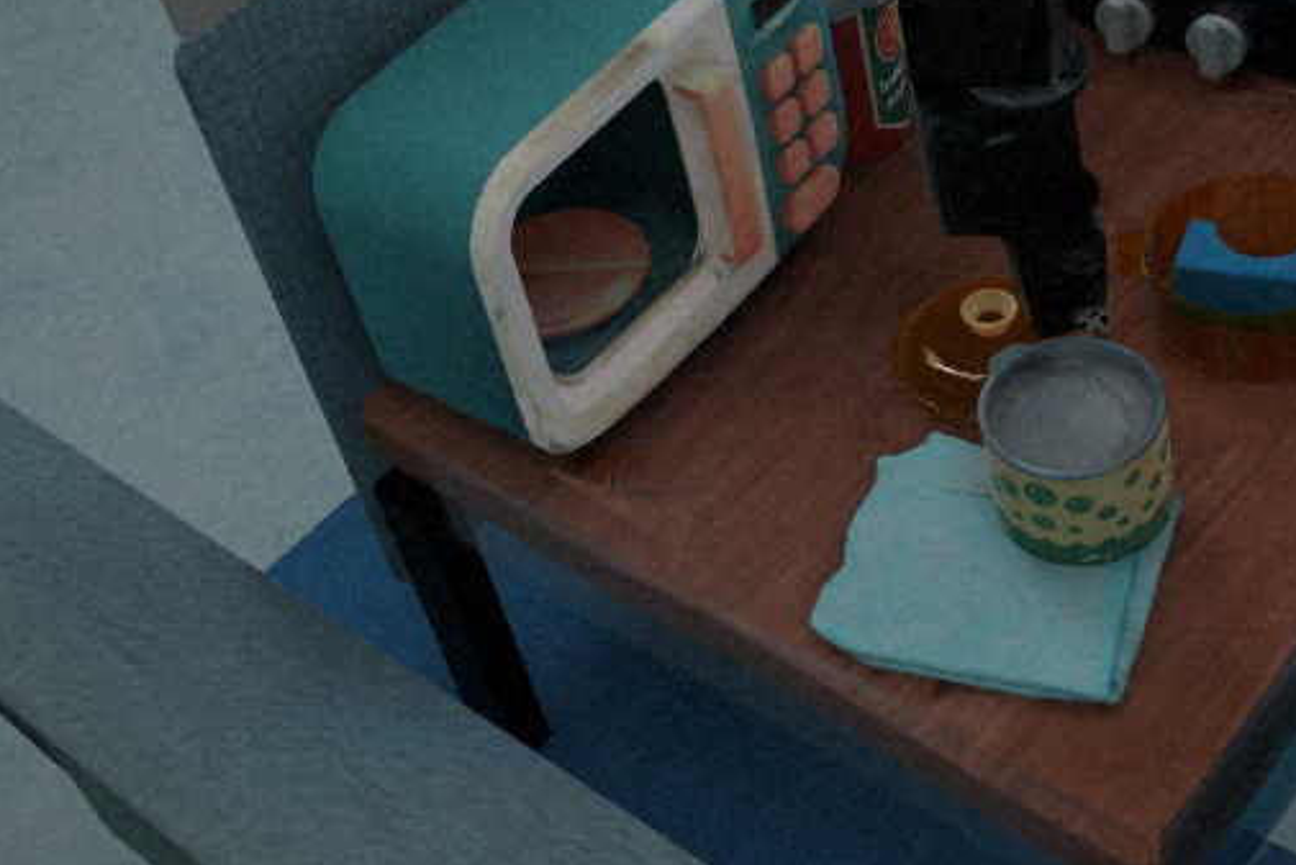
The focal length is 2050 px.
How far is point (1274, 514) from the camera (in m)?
0.76
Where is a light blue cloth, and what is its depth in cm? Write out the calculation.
Position in the image: (950, 558)
Edges: (847, 535), (1149, 609)
Size in the image = √((1149 − 847)² + (609 − 535)²) = 311 px
True size ≈ 11.7 cm
Distance from the camera = focal length × true size ÷ size in the image = 2050 × 11.7 ÷ 311 = 77.1 cm
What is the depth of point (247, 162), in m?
0.82
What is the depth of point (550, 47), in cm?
80.9
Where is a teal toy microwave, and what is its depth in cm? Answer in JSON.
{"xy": [594, 96], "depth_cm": 78.0}
